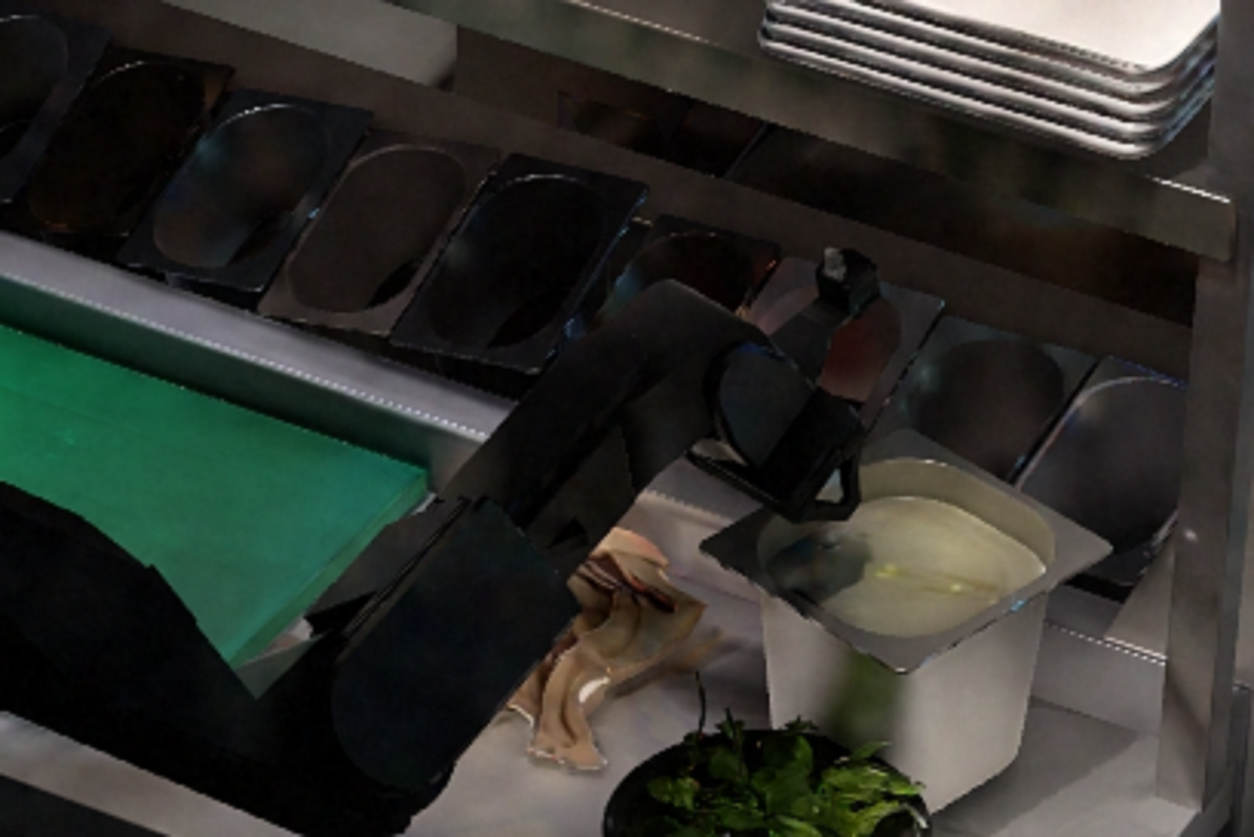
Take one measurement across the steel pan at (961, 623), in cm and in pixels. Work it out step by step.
True size ≈ 18.5 cm
Edge pixels: (738, 521), (1030, 681)
Size in pixels = sqrt((1030 - 738)^2 + (681 - 521)^2) = 333 px
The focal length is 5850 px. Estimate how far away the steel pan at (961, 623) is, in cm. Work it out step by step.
Distance from the camera = focal length * true size / size in pixels = 5850 * 18.5 / 333 = 325.0 cm
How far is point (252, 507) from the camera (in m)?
3.423
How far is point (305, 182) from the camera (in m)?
3.665
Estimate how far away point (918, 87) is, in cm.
305.5
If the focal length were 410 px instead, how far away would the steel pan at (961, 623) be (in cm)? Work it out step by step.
Distance from the camera = focal length * true size / size in pixels = 410 * 18.5 / 333 = 22.8 cm
